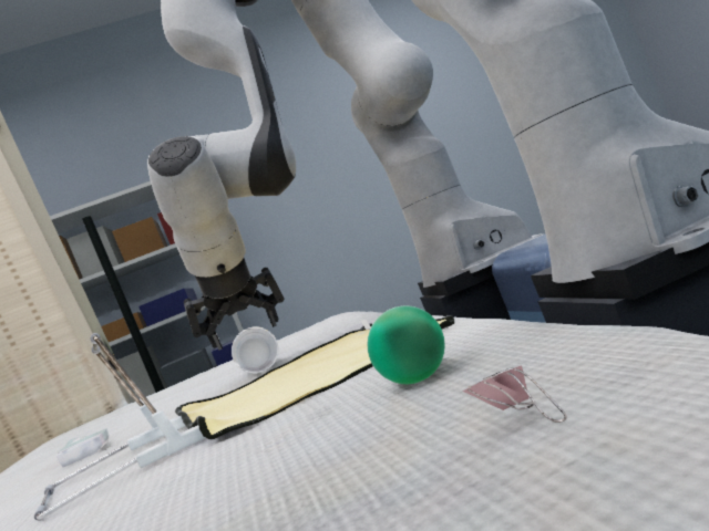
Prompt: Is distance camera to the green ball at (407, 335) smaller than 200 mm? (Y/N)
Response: N.

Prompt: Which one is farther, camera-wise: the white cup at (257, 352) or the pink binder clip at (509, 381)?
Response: The white cup.

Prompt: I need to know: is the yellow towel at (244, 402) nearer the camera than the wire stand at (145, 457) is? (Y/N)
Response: N.

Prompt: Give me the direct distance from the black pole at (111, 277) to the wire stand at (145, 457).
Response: 1741 mm.

